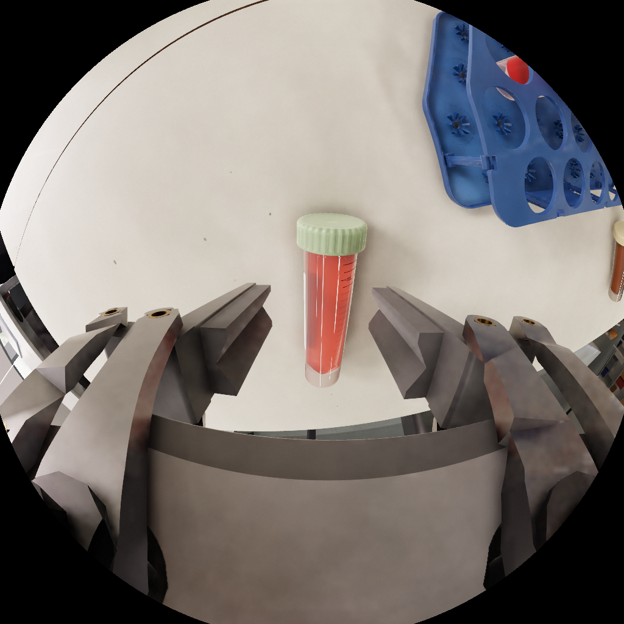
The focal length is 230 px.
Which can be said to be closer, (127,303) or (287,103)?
(287,103)

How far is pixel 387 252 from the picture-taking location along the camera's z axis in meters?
0.13

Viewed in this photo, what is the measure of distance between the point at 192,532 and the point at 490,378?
0.04 m

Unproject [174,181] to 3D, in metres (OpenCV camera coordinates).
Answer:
(-0.083, -0.079, 0.103)

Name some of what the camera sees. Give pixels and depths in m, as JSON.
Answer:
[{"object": "red test tube", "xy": [336, 292], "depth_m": 0.112}]

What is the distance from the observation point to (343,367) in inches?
7.49

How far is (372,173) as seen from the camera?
102 millimetres

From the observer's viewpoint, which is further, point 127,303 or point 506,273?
point 127,303

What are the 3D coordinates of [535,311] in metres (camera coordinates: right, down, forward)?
(0.220, -0.001, 0.146)

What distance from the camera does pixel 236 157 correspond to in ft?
0.32

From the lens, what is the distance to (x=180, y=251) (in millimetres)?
131

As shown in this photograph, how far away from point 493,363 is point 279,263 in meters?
0.13

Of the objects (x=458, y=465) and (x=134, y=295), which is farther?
(x=134, y=295)

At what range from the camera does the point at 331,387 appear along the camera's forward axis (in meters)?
0.21

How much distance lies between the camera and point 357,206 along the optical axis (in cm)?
11.3

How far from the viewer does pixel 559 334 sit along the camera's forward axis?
16.3 centimetres

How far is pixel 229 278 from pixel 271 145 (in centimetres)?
8.7
